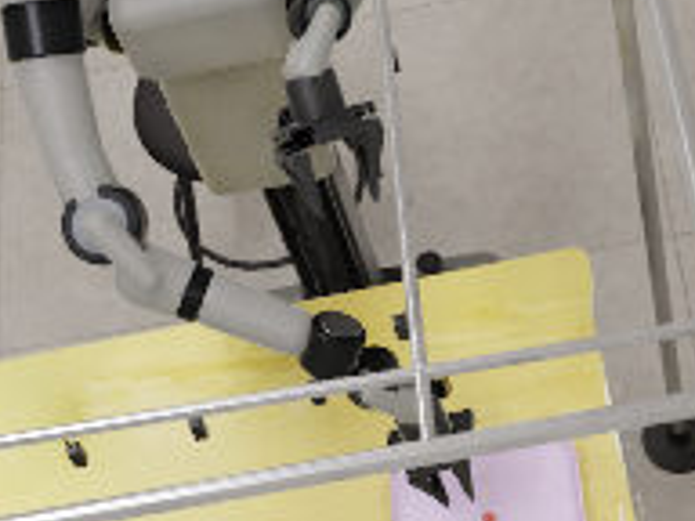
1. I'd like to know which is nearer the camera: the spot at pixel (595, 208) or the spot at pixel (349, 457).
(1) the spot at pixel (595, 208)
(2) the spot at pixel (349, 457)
2
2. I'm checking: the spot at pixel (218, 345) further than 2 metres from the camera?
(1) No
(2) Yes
2
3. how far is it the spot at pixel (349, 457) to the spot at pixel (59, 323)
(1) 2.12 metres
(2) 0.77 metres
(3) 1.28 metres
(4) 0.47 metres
1
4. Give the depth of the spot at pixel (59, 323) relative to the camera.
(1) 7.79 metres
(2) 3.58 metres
2
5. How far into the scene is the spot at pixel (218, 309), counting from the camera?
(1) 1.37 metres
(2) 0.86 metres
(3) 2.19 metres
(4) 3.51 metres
3
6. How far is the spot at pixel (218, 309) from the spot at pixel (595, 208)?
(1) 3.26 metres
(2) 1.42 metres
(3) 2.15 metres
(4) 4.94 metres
2
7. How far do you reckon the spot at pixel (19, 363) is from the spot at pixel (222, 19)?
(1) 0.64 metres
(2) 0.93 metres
1
